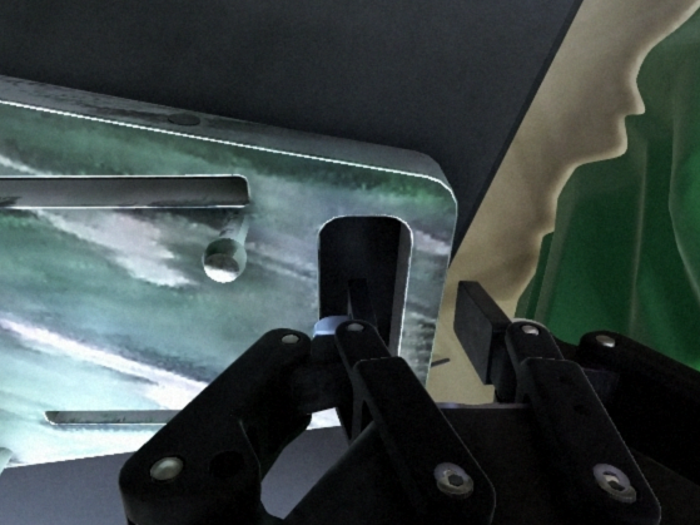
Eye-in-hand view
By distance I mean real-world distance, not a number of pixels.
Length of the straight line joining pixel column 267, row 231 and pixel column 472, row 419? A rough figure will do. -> roughly 8 centimetres
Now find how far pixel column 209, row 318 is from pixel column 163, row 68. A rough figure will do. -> roughly 8 centimetres
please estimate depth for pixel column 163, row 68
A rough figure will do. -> roughly 13 centimetres
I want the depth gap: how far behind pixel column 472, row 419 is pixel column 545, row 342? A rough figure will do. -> roughly 3 centimetres
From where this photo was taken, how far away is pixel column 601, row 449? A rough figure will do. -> roughly 8 centimetres
